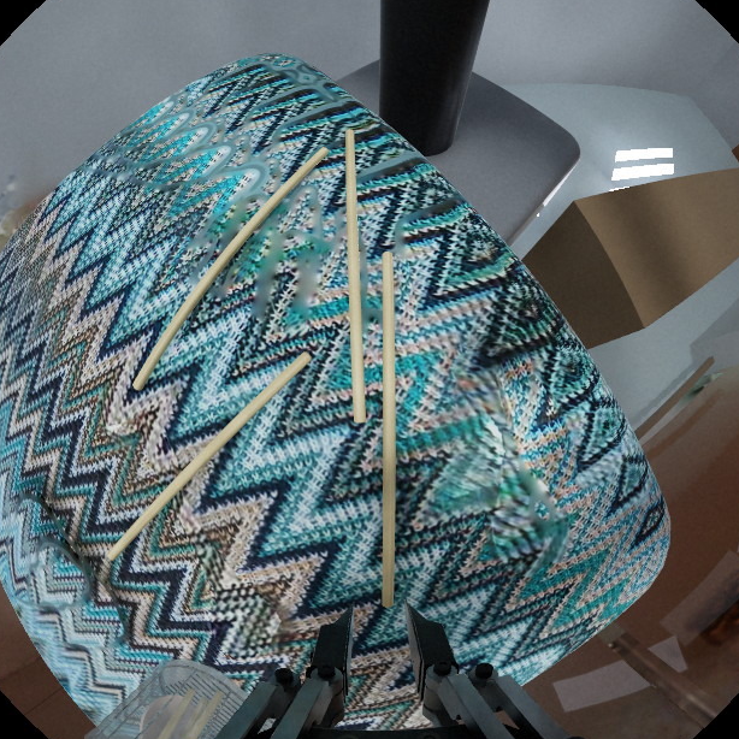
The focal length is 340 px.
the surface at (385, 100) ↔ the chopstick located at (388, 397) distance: 45.4 centimeters
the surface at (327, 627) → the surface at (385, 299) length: 15.8 centimeters
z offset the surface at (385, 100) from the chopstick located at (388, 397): 21.1 centimeters
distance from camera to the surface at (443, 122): 39.2 centimeters
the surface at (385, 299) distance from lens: 17.6 centimeters
